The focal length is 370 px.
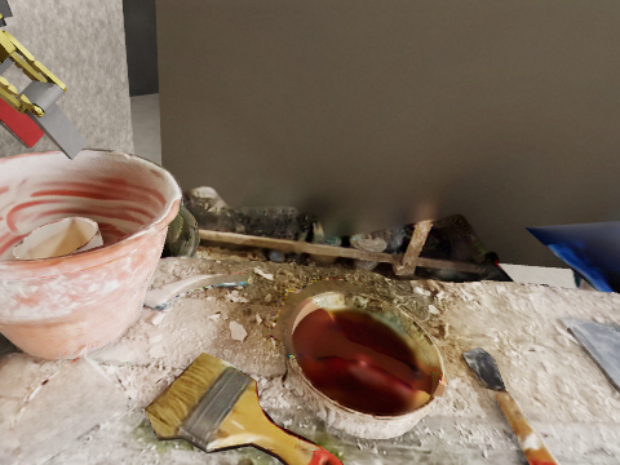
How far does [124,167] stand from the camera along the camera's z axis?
0.482 metres

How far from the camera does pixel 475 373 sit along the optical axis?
521 millimetres

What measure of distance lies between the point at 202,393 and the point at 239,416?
0.048 m

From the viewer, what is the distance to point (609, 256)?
1.129m

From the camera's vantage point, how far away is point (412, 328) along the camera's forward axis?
0.520 metres

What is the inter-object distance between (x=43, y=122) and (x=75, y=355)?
0.878 feet

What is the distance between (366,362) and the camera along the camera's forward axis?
0.474m

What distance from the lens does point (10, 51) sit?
25.6cm

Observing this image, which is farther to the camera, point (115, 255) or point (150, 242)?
point (150, 242)

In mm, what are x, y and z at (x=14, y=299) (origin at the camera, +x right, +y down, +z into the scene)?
(-257, 58, 302)

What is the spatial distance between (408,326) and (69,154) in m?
0.454

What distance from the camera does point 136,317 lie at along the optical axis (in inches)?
18.39

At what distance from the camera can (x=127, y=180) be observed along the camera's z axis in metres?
0.485

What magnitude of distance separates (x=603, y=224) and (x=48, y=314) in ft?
5.230

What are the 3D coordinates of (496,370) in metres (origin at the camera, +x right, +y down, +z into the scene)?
(0.250, 0.187, 0.534)

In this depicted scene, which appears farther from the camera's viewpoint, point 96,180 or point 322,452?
point 96,180

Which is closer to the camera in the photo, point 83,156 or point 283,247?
point 83,156
